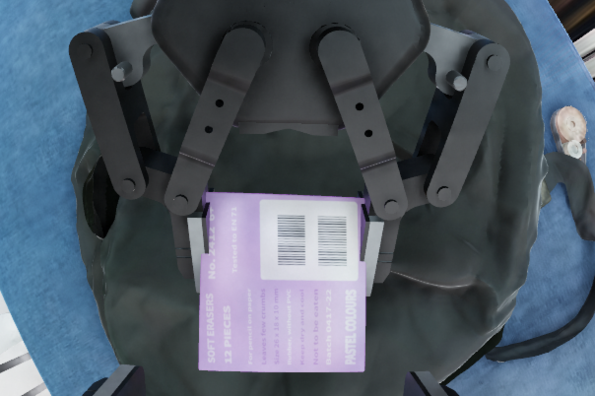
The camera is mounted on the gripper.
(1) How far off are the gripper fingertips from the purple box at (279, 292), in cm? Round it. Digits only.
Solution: 4
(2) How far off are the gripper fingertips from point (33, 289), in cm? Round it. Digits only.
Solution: 30
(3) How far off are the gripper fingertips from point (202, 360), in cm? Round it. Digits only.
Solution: 3
